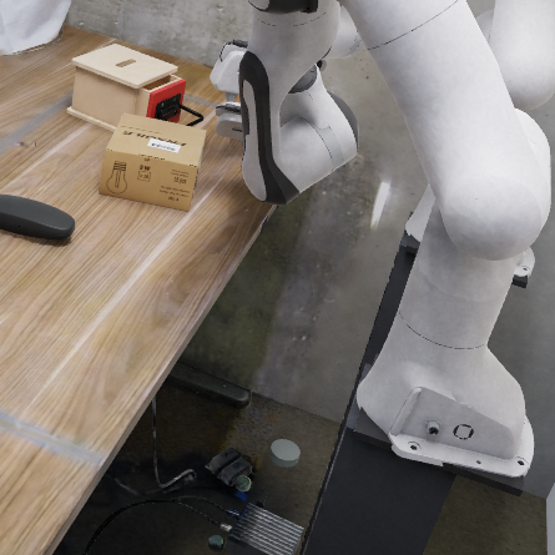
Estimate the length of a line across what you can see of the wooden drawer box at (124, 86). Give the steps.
Physical size ~ 21.3 cm
Endpoints: (73, 90), (185, 83)
Size in the image = sqrt((185 - 73)**2 + (90 - 83)**2) = 112 px
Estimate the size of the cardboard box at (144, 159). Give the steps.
Physical size ~ 15.3 cm
Endpoints: (105, 152), (199, 171)
Size in the image = sqrt((199 - 105)**2 + (171 - 152)**2) = 96 px
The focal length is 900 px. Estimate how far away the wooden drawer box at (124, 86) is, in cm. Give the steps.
Depth = focal length * physical size / size in the image = 900 * 21.3 / 112 = 171.2 cm
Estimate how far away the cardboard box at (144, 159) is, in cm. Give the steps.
Depth = focal length * physical size / size in the image = 900 * 15.3 / 96 = 143.4 cm
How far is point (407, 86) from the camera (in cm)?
91.6
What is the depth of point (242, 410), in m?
2.39
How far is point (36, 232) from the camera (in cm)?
130.6
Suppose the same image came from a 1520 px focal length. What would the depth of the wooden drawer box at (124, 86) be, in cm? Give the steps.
Depth = focal length * physical size / size in the image = 1520 * 21.3 / 112 = 289.1 cm
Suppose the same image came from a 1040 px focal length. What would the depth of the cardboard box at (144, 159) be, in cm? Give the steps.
Depth = focal length * physical size / size in the image = 1040 * 15.3 / 96 = 165.8 cm
